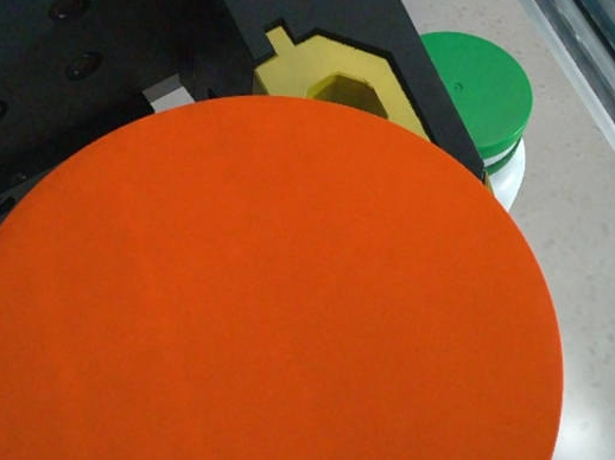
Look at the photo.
Say which is nearer to the lens: the spot at pixel x=368, y=44 or the spot at pixel x=239, y=276.
spot at pixel x=239, y=276
Out of the spot at pixel x=569, y=116 and the spot at pixel x=265, y=173, which is closer in?
spot at pixel x=265, y=173
The spot at pixel x=360, y=455 closer than 0.15 metres to the lens? Write 1 for yes and 0 for no.
1
How far off is the spot at pixel x=105, y=250 from whoever took this picture? (Unit: m) Leave out the unit.
0.073
how far the spot at pixel x=265, y=173 from the spot at pixel x=437, y=174
(Unit: m) Leave out the unit.
0.016
Depth reading at the spot at pixel x=437, y=174? (Unit: m) Leave out the unit.
0.077
